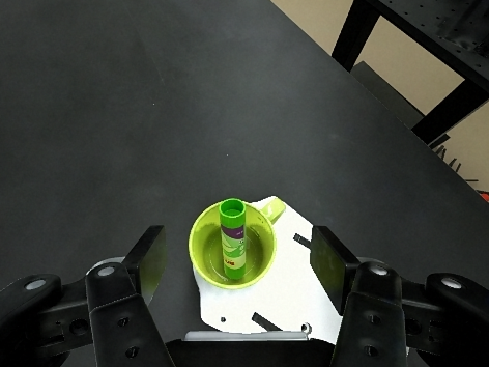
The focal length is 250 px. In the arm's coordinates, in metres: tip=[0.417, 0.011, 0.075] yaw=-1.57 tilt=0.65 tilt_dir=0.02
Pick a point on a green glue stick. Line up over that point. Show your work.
Green glue stick: pixel (230, 240)
Where the gripper would land: (236, 264)
Offset right in the image: about -0.006 m
Offset up in the image: about 0.021 m
Image right, in the arm's axes = (cos(yaw), sin(yaw)) = (cos(-1.57), sin(-1.57)) = (0.001, -1.000)
Image up, in the arm's axes = (-sin(yaw), cos(yaw)) = (1.000, 0.001)
Move = offset right * image right + offset up * image up = -0.006 * (0.001, -1.000) + 0.021 * (1.000, 0.001) = (0.021, 0.006) m
Goal = tip + move = (0.417, 0.011) + (0.021, 0.006) = (0.438, 0.017) m
Length of the move = sqrt(0.021^2 + 0.006^2) = 0.022 m
Lined up to begin with (within 0.02 m)? 0.022 >= 0.02, so no
